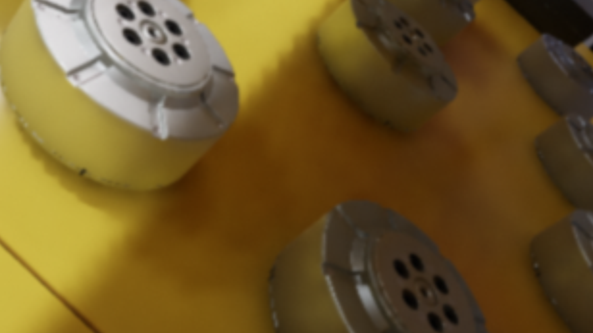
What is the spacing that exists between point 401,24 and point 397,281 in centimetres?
23.0

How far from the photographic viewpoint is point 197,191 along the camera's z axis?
0.295m

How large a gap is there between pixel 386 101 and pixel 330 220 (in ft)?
0.559

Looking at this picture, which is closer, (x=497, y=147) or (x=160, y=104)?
(x=160, y=104)

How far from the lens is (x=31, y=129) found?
246 mm

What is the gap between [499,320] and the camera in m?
0.402

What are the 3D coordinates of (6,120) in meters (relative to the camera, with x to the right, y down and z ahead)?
(-0.103, -0.016, 0.246)

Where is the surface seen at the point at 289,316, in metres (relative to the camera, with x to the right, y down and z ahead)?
(-0.003, 0.055, 0.270)

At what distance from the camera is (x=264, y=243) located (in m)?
0.305

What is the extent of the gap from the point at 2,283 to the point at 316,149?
0.670ft

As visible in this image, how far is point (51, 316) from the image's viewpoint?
213 mm

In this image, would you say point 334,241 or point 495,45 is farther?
point 495,45

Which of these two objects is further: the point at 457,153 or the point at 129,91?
the point at 457,153

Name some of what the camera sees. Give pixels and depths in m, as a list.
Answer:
- dark box (576, 10): 0.884 m

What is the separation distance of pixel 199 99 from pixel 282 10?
201mm

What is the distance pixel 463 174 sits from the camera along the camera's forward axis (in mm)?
489

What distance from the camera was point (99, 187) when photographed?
0.258 m

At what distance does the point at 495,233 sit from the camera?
1.529 feet
